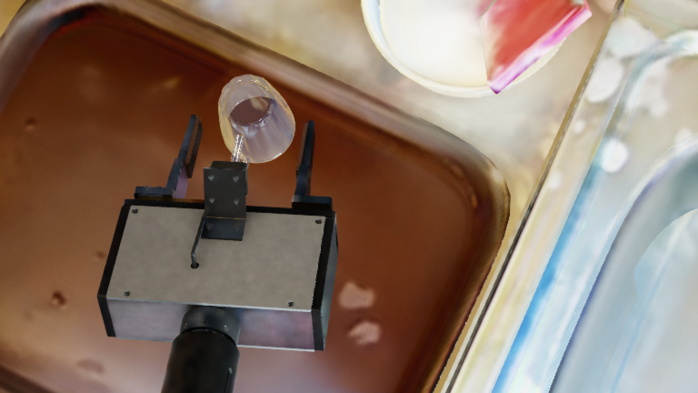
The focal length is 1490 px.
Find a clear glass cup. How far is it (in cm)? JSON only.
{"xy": [249, 103], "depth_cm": 103.6}
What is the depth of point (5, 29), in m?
1.114
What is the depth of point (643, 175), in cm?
105.2
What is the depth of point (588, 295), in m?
1.033
